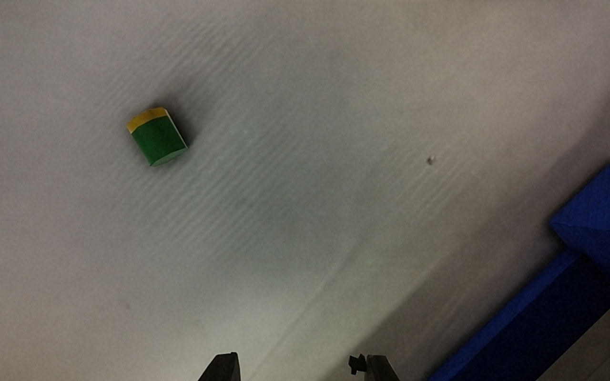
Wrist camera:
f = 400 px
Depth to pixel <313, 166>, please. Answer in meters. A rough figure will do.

approx. 0.18 meters

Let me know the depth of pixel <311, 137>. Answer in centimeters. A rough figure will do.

approx. 18 centimeters

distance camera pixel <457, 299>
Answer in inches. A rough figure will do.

approx. 7 inches

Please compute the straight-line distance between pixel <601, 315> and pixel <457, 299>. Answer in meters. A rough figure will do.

approx. 0.06 meters

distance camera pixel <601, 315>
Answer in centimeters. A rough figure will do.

approx. 18 centimeters

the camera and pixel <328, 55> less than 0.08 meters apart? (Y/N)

N

